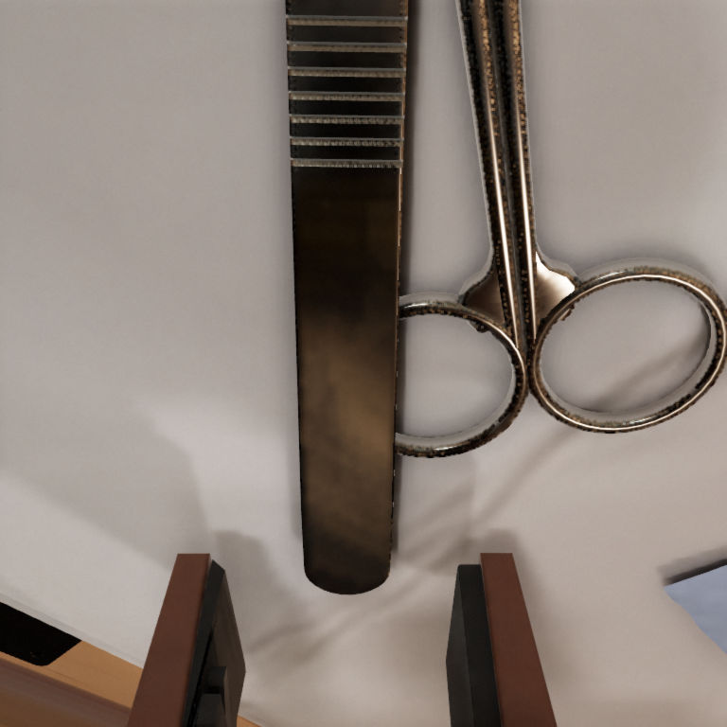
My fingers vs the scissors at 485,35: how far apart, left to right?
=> Right: 0.013 metres
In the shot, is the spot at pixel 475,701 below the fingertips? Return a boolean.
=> True
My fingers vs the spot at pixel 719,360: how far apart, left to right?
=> Right: 0.044 metres
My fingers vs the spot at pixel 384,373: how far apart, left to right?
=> Right: 0.005 metres
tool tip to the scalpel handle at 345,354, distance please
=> 0.044 metres
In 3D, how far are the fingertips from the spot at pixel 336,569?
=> 0.006 metres
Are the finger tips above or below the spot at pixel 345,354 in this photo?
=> Below
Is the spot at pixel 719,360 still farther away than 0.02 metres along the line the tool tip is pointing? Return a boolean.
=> False
